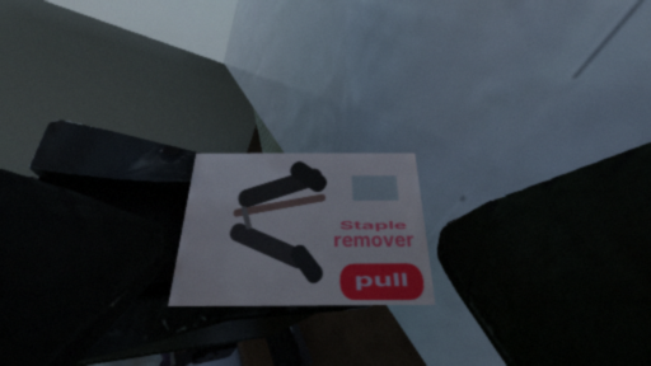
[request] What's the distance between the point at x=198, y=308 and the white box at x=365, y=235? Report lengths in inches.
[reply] Looks like 2.5 inches.
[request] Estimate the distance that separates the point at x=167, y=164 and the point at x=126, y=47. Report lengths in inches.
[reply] Around 72.7 inches.
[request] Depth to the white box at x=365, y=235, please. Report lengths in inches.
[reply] Its depth is about 2.3 inches.
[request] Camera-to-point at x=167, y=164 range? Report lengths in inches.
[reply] Somewhere near 3.9 inches.
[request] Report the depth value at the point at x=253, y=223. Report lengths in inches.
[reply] Looks like 2.3 inches.
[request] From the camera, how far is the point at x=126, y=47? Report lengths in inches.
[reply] Maybe 54.9 inches.
